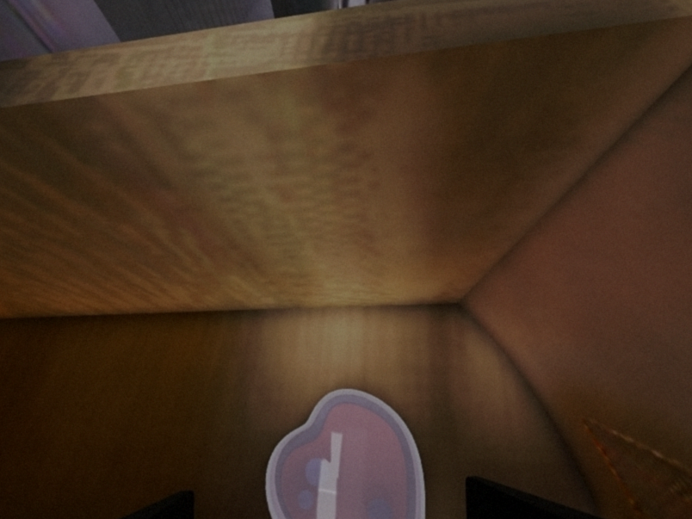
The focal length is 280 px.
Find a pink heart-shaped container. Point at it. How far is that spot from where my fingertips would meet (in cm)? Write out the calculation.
Where the fingertips would meet: pixel (329, 511), depth ≈ 6.3 cm
Pink heart-shaped container: pixel (355, 506), depth ≈ 8.9 cm
Forward = object depth - fingertip depth = 8.9 - 6.3 = 2.6 cm
Right of the fingertips ≈ 0.9 cm
Down from the fingertips ≈ 2.0 cm
Total distance = √(forward² + right² + down²) = √(2.6² + 0.9² + 2.0²) = 3.4 cm
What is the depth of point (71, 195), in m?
0.063
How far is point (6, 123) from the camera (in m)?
0.047
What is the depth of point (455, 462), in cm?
10.2
